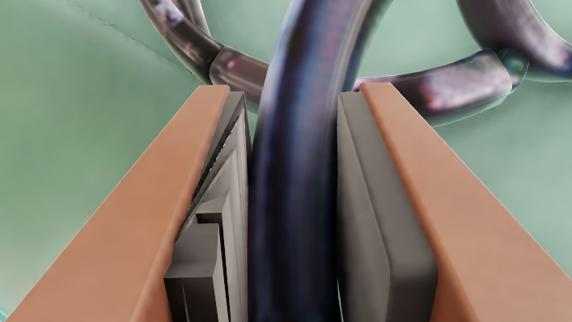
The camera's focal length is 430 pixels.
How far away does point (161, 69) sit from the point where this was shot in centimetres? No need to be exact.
17
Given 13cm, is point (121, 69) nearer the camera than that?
No.
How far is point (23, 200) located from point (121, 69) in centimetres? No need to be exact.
6
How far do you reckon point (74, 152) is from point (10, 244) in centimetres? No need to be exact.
4
